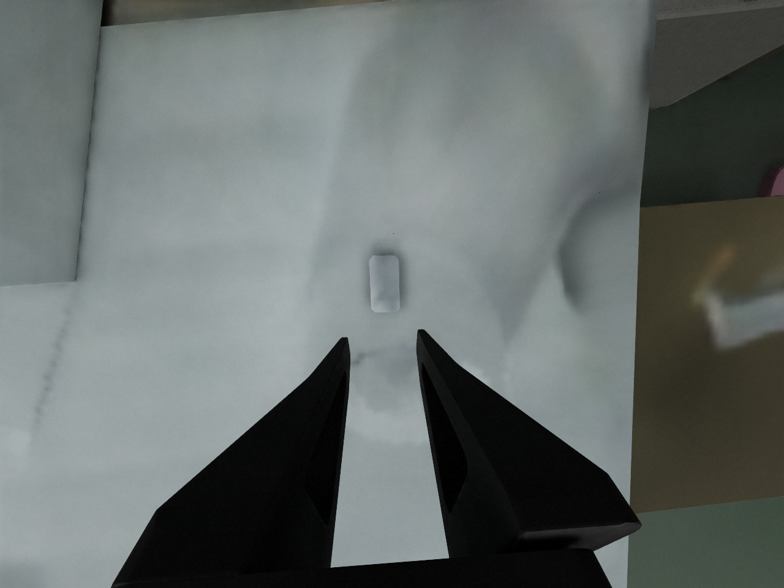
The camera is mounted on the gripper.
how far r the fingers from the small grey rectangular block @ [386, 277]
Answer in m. 0.052 meters
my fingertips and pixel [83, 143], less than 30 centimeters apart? yes
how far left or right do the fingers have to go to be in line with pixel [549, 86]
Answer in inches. right: 4.2 inches
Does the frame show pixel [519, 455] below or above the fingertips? below
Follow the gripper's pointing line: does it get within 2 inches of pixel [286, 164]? no
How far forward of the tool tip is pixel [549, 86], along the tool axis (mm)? 105 millimeters
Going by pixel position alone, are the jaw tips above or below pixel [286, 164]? below
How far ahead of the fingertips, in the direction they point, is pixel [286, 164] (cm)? 8.8 centimeters
